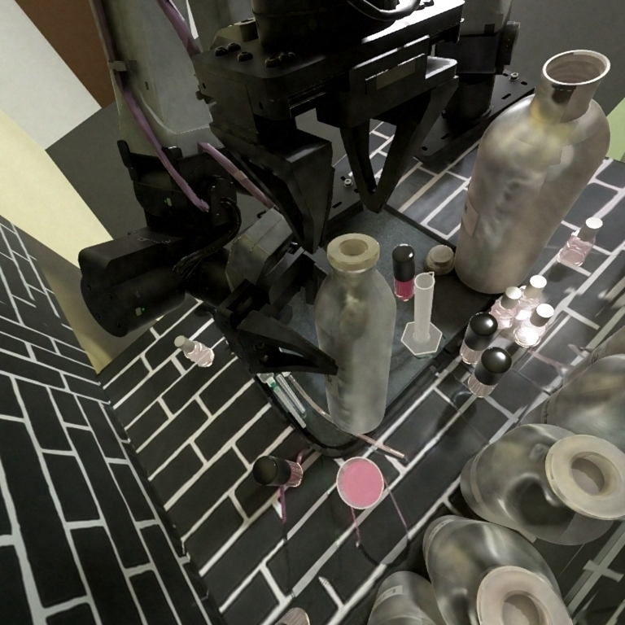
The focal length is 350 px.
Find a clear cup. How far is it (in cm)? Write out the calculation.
Pixel: (356, 486)
Edges: (341, 465), (377, 500)
Span in pixels = √((377 - 341)² + (500 - 465)²) = 50 px
True span ≈ 4.8 cm
Depth = focal length · true span / span in pixels = 350 · 4.8 / 50 = 33.6 cm
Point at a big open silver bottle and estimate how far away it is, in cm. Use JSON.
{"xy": [552, 128], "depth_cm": 25.2}
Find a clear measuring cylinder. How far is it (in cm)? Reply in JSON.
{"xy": [416, 338], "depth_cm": 41.1}
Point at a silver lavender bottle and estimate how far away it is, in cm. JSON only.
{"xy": [360, 297], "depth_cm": 23.3}
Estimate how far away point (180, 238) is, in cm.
29.8
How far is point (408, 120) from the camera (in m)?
0.170
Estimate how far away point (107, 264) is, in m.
0.253
